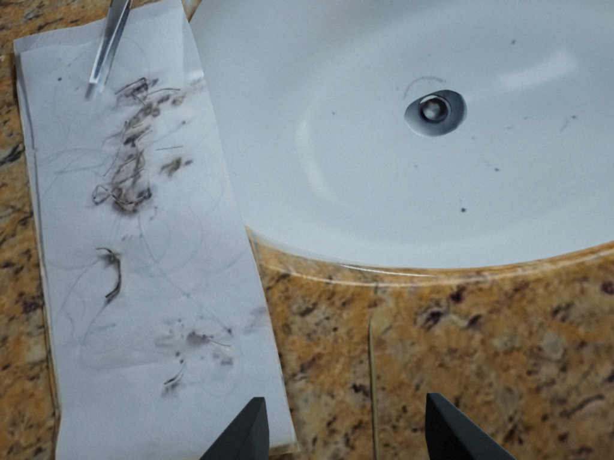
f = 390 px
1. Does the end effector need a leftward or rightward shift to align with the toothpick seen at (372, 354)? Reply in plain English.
Horizontally, the toothpick seen at (372, 354) is offset from the gripper to the right.
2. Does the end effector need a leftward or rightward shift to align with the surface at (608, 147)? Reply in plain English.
Horizontally, the surface at (608, 147) is offset from the gripper to the right.
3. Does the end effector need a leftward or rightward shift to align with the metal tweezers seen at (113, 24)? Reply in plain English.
Horizontally, the metal tweezers seen at (113, 24) is offset from the gripper to the left.
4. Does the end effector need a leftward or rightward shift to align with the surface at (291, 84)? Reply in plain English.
Horizontally, the surface at (291, 84) is offset from the gripper to the left.
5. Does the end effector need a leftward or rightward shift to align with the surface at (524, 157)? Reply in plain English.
Horizontally, the surface at (524, 157) is offset from the gripper to the right.
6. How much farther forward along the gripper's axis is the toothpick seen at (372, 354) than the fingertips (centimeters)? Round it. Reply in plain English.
The forward offset of the toothpick seen at (372, 354) from the gripper's fingertips along the gripper's pointing direction is 6 centimeters.
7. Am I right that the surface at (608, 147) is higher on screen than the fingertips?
Yes.
